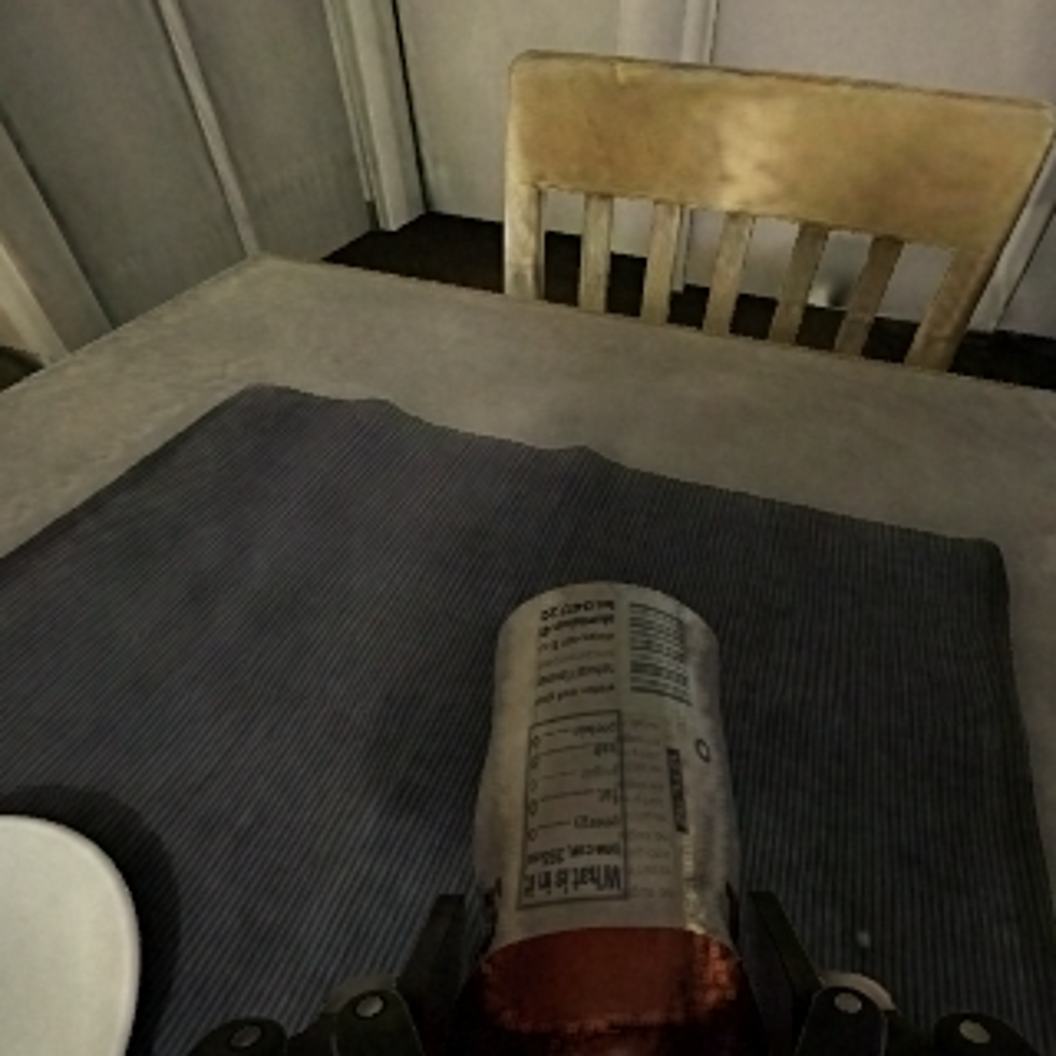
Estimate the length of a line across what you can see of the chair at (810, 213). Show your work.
Real size ≈ 40.8 cm
Edge pixels: (505, 178), (1009, 237)
Apparent size = √((1009 − 505)² + (237 − 178)²) = 507 px
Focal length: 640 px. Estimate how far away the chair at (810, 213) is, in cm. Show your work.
Distance = focal length × real size / apparent size = 640 × 40.8 / 507 = 51.5 cm
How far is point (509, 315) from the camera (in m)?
0.493
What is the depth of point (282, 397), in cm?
39.9
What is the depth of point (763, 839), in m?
0.220
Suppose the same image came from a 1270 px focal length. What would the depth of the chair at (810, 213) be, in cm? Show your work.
Distance = focal length × real size / apparent size = 1270 × 40.8 / 507 = 102.2 cm
